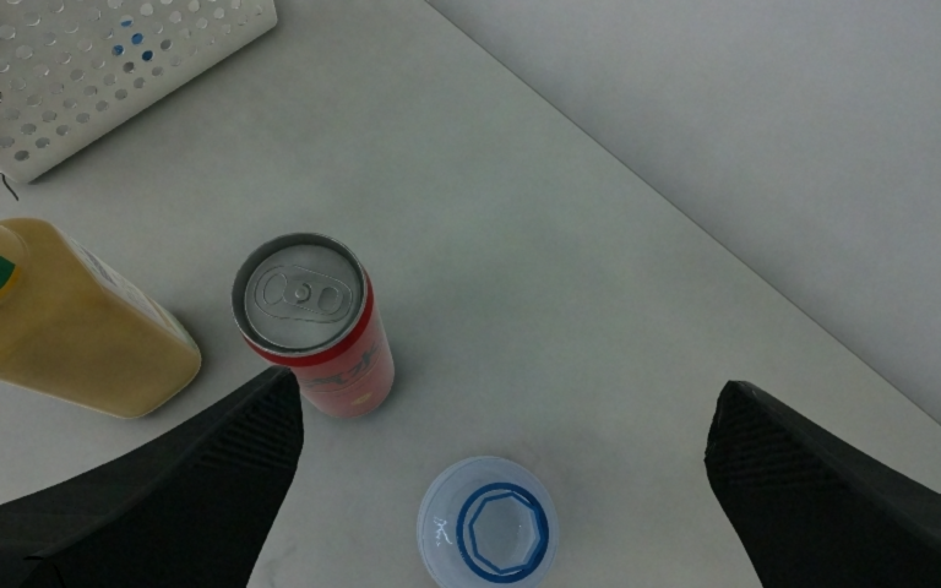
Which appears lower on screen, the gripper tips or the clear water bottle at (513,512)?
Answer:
The clear water bottle at (513,512)
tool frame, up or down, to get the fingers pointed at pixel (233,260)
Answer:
Down
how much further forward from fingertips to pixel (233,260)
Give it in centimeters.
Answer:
25.3cm
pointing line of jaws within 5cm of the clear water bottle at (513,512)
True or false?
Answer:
False
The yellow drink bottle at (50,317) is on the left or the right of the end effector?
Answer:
Left
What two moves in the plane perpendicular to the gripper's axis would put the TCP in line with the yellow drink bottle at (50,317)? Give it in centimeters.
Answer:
Left: 18.5cm; down: 2.8cm
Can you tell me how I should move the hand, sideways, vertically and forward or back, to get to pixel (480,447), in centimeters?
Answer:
Left: 1.0cm; down: 15.5cm; forward: 17.9cm
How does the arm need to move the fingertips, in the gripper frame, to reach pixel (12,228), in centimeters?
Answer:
Left: 20.5cm; up: 0.5cm; forward: 11.4cm
